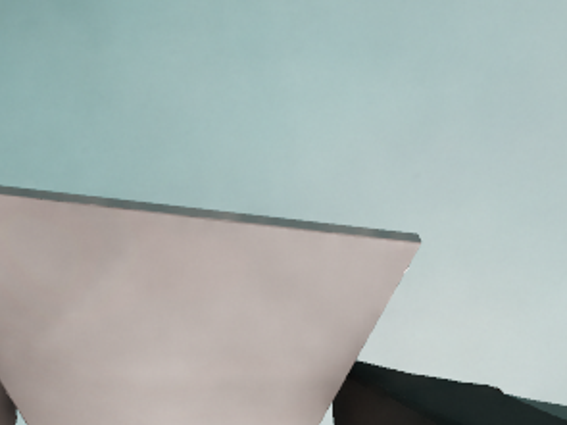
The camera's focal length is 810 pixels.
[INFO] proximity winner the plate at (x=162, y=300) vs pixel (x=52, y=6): the plate at (x=162, y=300)
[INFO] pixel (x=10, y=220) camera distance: 0.096m
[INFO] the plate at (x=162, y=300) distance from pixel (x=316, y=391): 0.025m
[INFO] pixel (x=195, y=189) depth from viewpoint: 0.184m
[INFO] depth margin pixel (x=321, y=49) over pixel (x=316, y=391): 0.063m
